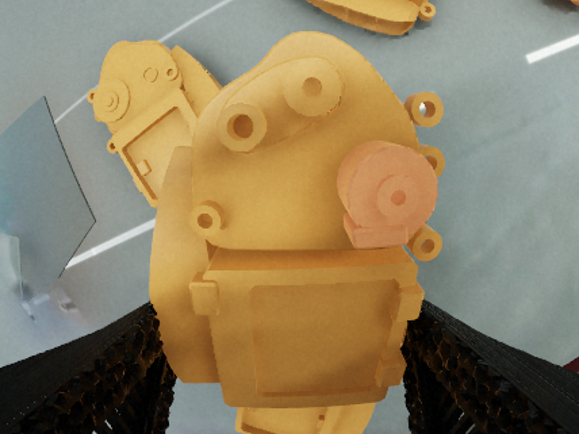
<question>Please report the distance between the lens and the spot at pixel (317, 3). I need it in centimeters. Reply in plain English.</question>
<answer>The camera sees the spot at pixel (317, 3) at a depth of 14.7cm.</answer>
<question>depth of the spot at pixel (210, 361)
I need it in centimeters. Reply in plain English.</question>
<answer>Looking through the camera, the spot at pixel (210, 361) is about 8.5cm away.</answer>
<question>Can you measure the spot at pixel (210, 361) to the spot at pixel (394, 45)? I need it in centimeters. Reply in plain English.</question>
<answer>Measured point to point, the spot at pixel (210, 361) and the spot at pixel (394, 45) are 16.8cm apart.</answer>
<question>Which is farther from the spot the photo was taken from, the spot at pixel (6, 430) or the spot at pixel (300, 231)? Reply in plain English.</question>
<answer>Seen from the camera, of the spot at pixel (6, 430) and the spot at pixel (300, 231) the further one is the spot at pixel (300, 231).</answer>
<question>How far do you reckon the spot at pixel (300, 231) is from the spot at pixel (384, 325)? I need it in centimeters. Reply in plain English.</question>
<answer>The vector from the spot at pixel (300, 231) to the spot at pixel (384, 325) has a length of 3.2cm.</answer>
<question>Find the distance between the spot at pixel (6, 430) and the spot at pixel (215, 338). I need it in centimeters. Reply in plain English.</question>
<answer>The segment joining the spot at pixel (6, 430) and the spot at pixel (215, 338) has a length of 5.4cm.</answer>
